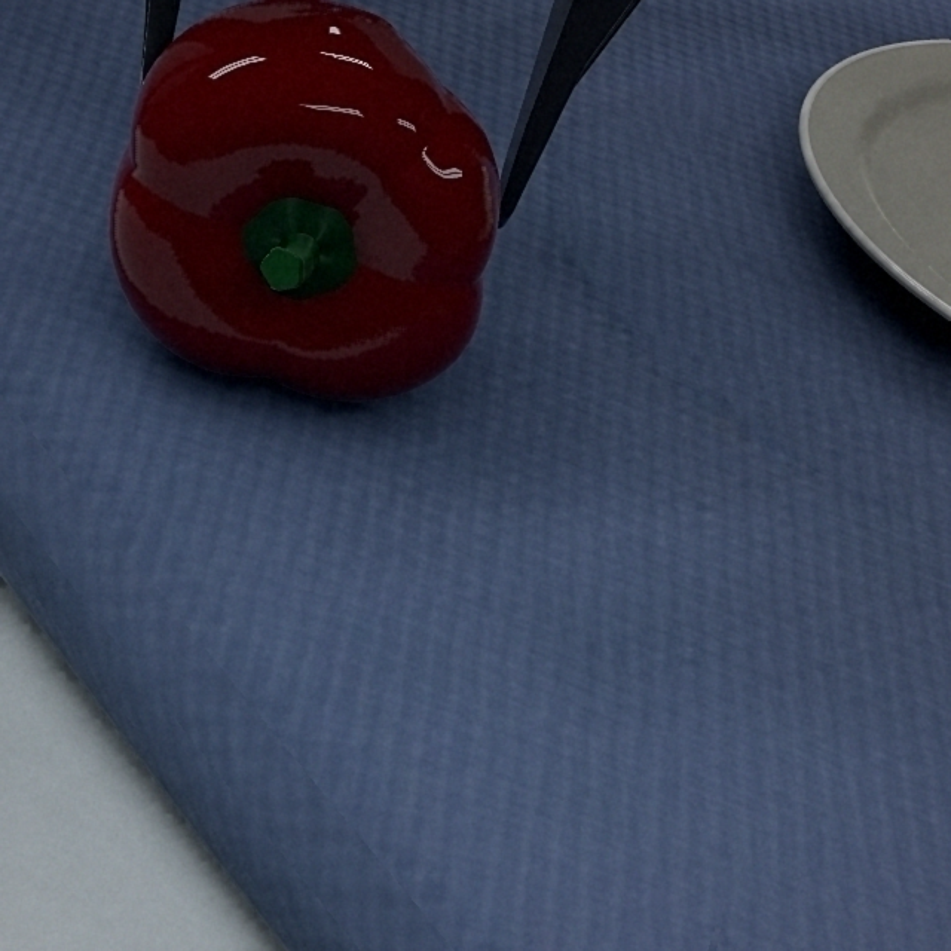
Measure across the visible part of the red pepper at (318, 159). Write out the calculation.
Real size ≈ 7.4 cm
Edges: (265, 377), (356, 7)
Size in pixels = √((356 - 265)² + (377 - 7)²) = 381 px
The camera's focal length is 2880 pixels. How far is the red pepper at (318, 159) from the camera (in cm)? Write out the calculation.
Distance = focal length × real size / size in pixels = 2880 × 7.4 / 381 = 55.9 cm
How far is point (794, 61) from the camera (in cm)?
78.2
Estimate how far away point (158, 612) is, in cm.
53.0
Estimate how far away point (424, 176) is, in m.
0.55
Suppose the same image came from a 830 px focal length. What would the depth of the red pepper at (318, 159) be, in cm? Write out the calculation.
Distance = focal length × real size / size in pixels = 830 × 7.4 / 381 = 16.1 cm
